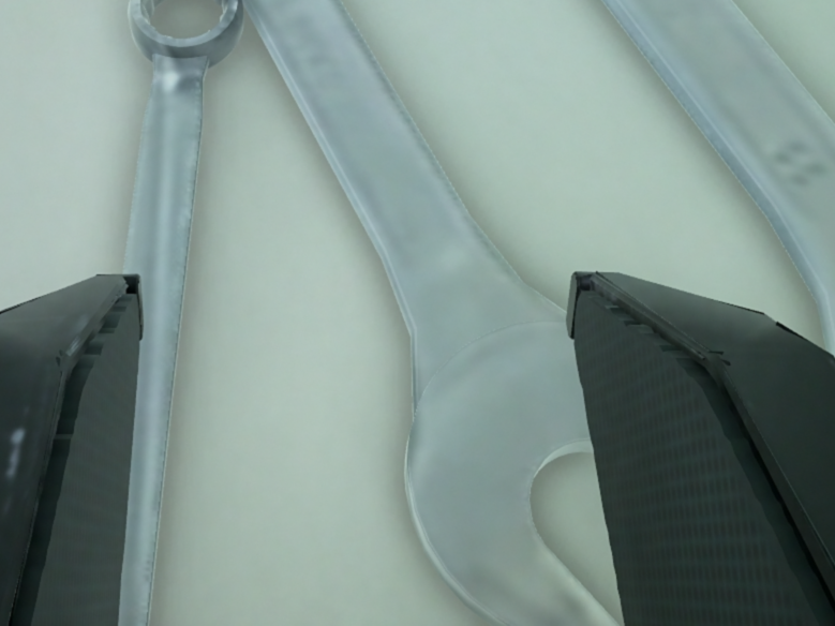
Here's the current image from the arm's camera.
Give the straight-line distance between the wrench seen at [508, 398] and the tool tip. 7.7 cm
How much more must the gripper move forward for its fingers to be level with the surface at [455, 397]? 5.2 cm
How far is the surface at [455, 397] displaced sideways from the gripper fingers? 1.9 cm right
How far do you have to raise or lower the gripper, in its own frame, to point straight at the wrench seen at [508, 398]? 5.0 cm down
